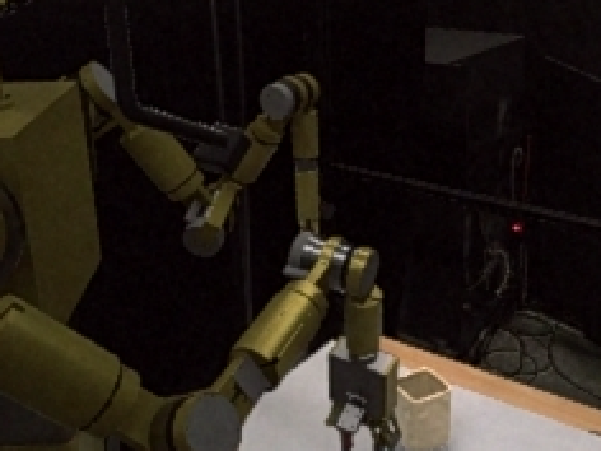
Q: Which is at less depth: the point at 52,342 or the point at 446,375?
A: The point at 52,342, it seems.
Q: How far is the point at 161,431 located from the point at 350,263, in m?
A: Looks like 0.319 m.
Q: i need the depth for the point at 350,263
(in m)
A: Maybe 1.051 m.
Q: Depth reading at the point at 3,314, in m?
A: Approximately 0.804 m.
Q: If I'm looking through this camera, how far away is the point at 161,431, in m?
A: The point at 161,431 sits about 0.866 m away.
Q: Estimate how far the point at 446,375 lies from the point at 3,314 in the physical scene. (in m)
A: Just about 0.995 m.
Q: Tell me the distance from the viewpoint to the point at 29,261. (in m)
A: It's roughly 1.030 m from the lens.
